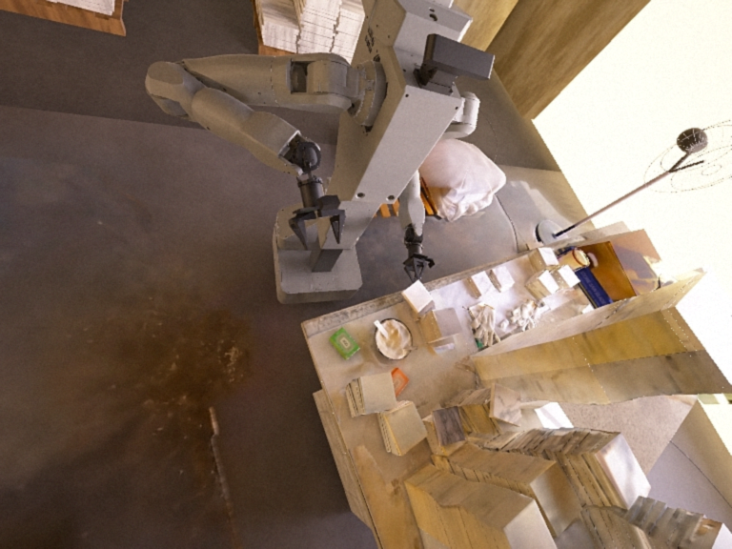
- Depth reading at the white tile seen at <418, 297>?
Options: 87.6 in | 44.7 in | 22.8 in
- 44.7 in
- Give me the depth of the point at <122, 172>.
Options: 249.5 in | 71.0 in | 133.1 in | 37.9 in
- 71.0 in
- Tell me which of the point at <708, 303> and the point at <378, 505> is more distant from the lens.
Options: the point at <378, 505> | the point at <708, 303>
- the point at <378, 505>
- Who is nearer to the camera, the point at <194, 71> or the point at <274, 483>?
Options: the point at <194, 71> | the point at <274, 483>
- the point at <194, 71>
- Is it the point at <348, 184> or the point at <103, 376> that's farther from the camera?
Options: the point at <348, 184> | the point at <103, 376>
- the point at <103, 376>
